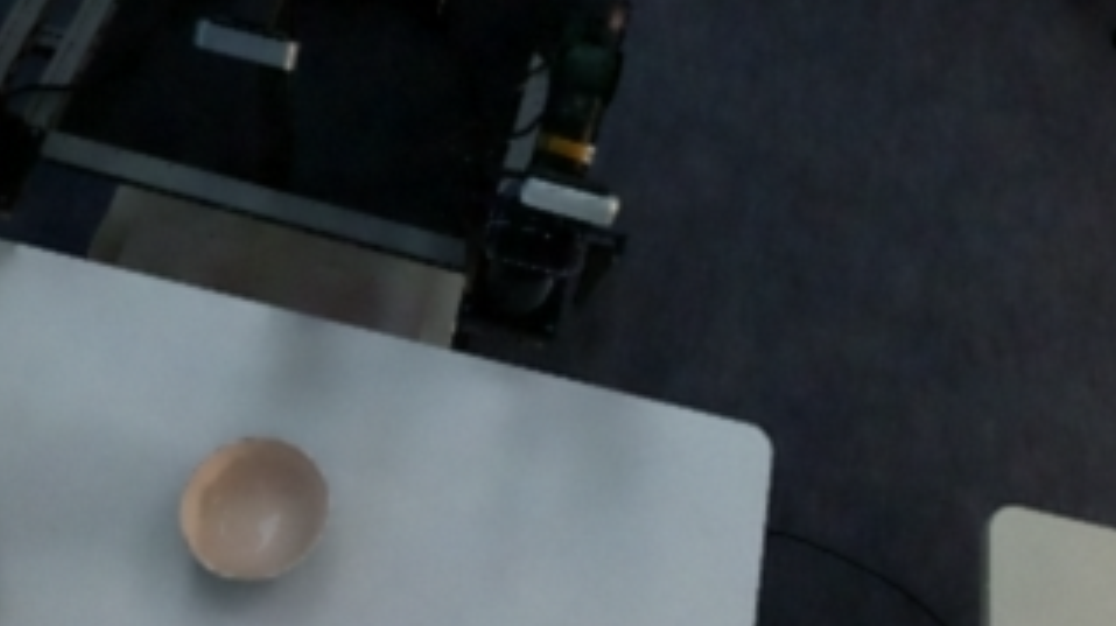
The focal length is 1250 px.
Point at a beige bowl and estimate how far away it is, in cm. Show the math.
Position in the image: (260, 487)
Opposite edges: (204, 458), (303, 557)
Apparent size = sqrt((303 - 204)**2 + (557 - 458)**2) = 140 px
True size ~ 14.5 cm
Depth = focal length * true size / apparent size = 1250 * 14.5 / 140 = 129.5 cm
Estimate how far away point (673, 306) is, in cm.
245.1
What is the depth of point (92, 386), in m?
1.355
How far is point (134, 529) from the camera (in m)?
1.295
